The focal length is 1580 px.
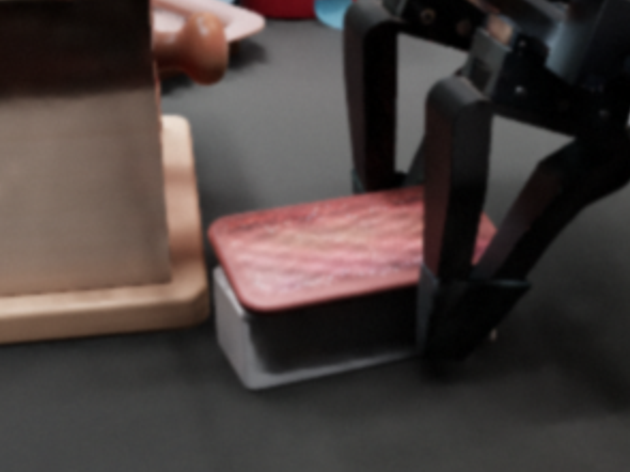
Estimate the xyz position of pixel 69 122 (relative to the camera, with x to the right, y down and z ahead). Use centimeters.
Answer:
(-6.6, -3.1, 43.0)

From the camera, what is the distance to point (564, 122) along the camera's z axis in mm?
380

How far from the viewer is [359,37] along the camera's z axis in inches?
17.08

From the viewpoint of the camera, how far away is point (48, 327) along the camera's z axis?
44.6cm

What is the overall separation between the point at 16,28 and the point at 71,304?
0.260ft

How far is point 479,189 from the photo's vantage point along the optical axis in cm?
38.3

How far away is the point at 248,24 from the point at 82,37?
0.820 ft

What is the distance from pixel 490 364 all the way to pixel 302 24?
319 millimetres

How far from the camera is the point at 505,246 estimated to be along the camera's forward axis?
406mm

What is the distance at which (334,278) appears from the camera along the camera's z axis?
1.357ft

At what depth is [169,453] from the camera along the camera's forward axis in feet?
1.295

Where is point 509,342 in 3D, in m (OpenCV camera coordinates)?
(0.054, 0.030, 0.439)

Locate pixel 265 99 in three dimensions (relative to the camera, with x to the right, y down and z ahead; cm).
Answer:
(-1.9, -5.4, 62.7)

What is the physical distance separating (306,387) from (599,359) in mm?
80

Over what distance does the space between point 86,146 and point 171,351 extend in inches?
2.42

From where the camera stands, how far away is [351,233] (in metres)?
0.430

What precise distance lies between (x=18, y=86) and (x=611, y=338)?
0.176 m

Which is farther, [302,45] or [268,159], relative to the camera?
[302,45]

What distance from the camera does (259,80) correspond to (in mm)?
648
